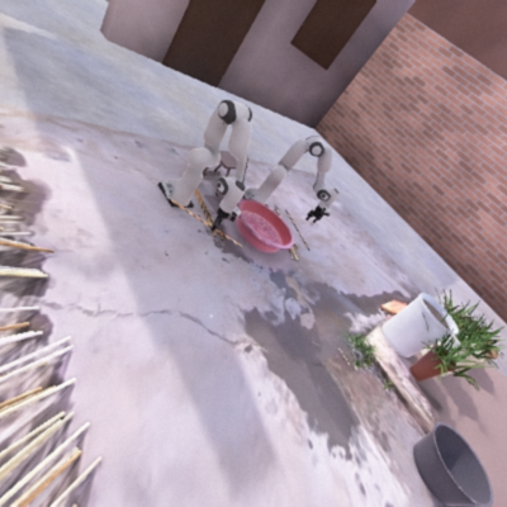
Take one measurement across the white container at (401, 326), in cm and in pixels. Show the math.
True size ~ 47.8 cm
Opposite edges: (394, 349), (444, 308)
Size in the image = sqrt((444 - 394)**2 + (349 - 308)**2) = 65 px
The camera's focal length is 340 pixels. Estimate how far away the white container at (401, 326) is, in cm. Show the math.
Depth = focal length * true size / size in the image = 340 * 47.8 / 65 = 250.0 cm
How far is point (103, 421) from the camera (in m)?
1.08
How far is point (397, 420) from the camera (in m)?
1.96
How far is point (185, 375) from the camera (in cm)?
136.6
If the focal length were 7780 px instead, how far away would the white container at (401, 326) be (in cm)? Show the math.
Depth = focal length * true size / size in the image = 7780 * 47.8 / 65 = 5721.3 cm
